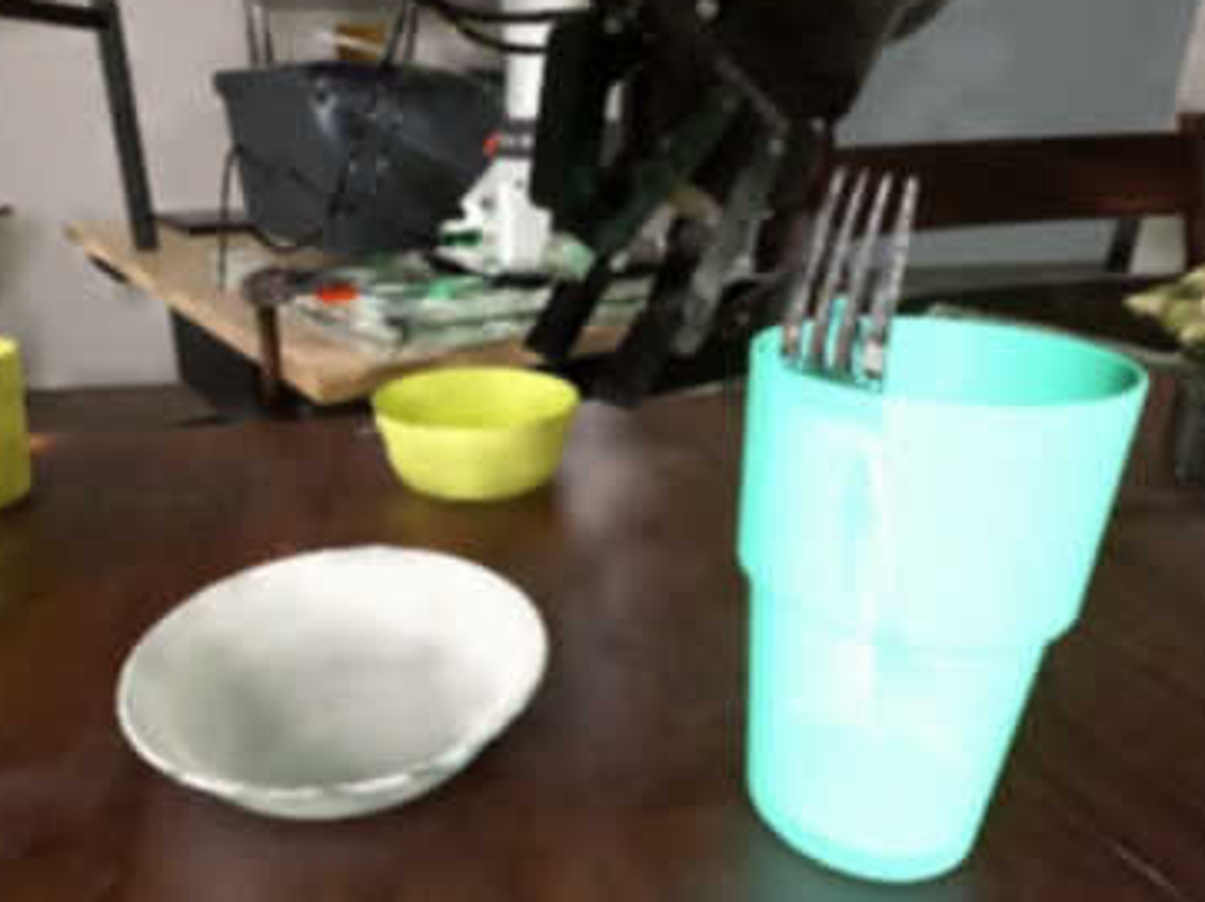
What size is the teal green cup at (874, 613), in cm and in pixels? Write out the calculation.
Real size ~ 15.7 cm
Opposite edges: (803, 851), (963, 320)
Size in the image = sqrt((963 - 803)**2 + (851 - 320)**2) = 555 px
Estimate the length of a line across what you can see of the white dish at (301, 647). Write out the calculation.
Real size ~ 13.1 cm
Opposite edges: (119, 719), (545, 648)
Size in the image = sqrt((545 - 119)**2 + (719 - 648)**2) = 432 px
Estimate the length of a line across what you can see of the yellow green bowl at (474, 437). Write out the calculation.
Real size ~ 10.0 cm
Opposite edges: (382, 432), (565, 432)
Size in the image = 565 - 382 = 183 px
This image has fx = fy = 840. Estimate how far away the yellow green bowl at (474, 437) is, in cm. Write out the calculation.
Distance from the camera = focal length * real size / size in the image = 840 * 10.0 / 183 = 45.9 cm
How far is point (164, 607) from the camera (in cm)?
36.6
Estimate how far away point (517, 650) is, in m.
0.285
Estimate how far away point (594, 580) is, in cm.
38.2
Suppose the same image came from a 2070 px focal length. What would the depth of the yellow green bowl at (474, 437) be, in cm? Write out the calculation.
Distance from the camera = focal length * real size / size in the image = 2070 * 10.0 / 183 = 113.1 cm
